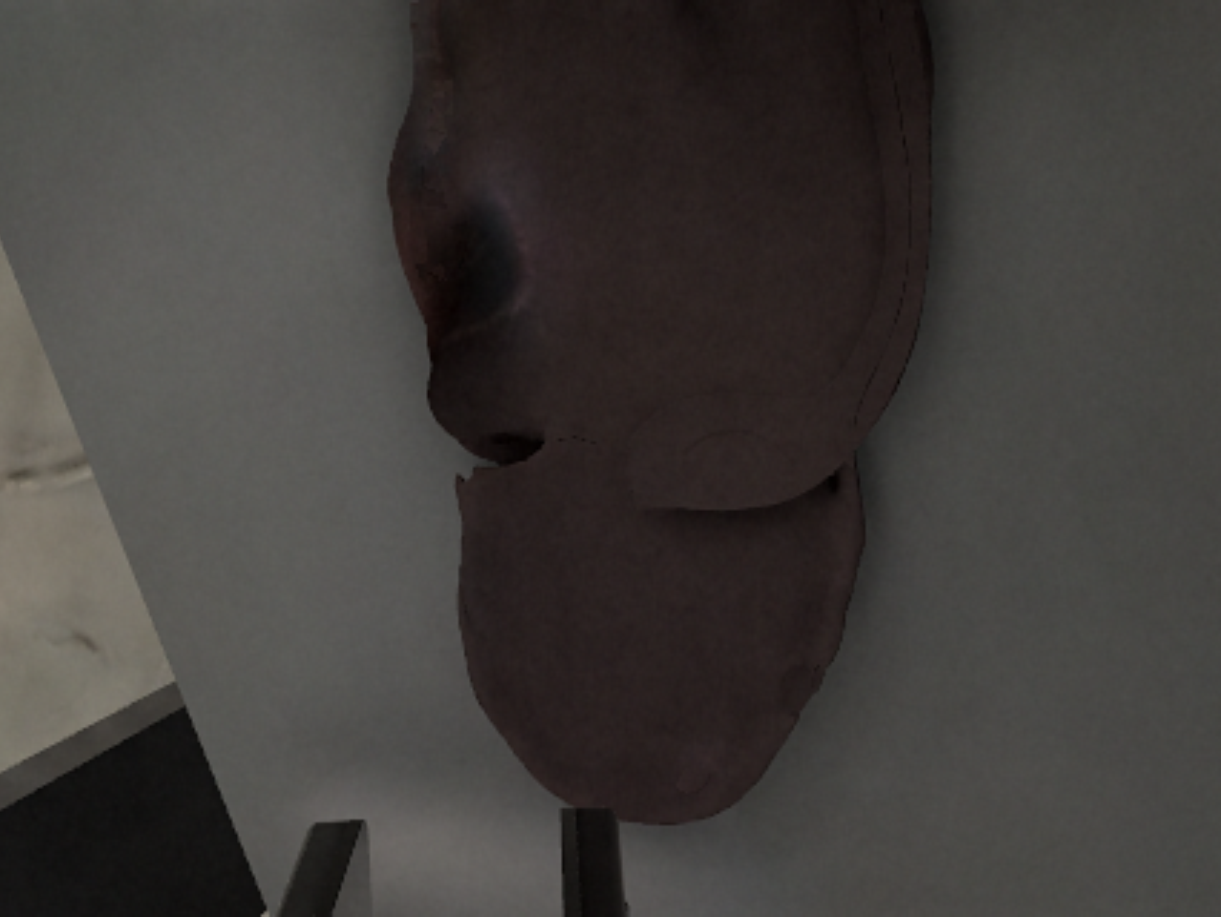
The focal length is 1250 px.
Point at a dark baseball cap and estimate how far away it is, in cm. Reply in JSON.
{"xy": [697, 227], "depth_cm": 32.4}
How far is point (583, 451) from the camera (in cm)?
34.7
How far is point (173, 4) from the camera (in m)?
0.39
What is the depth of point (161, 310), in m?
0.40
